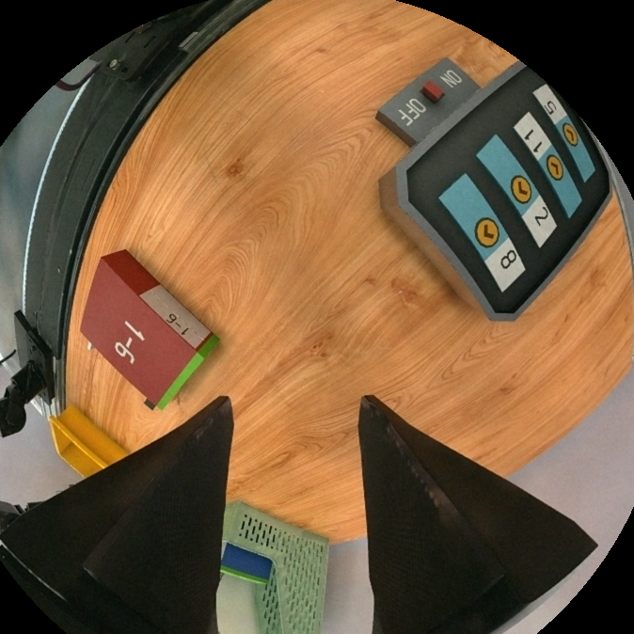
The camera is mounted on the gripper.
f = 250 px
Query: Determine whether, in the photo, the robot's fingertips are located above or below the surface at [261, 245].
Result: below
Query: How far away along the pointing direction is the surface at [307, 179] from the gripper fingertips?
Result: 9.6 centimeters
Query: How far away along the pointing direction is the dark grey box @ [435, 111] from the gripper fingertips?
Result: 4.6 centimeters
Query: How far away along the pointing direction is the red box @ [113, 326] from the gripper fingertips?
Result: 12.0 centimeters
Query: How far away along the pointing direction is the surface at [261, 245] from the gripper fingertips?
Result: 11.7 centimeters
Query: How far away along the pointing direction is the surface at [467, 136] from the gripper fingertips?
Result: 2.6 centimeters
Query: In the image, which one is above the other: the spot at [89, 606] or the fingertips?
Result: the fingertips
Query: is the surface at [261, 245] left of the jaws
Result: yes
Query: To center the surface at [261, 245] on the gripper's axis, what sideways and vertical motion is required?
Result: left 3.1 centimeters, then up 9.5 centimeters
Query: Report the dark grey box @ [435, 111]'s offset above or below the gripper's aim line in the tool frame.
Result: up 19.2 centimeters
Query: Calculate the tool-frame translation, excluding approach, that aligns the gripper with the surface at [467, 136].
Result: right 9.8 centimeters, then up 15.4 centimeters
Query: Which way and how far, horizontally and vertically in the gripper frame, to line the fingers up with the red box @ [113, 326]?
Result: left 18.5 centimeters, then up 3.4 centimeters
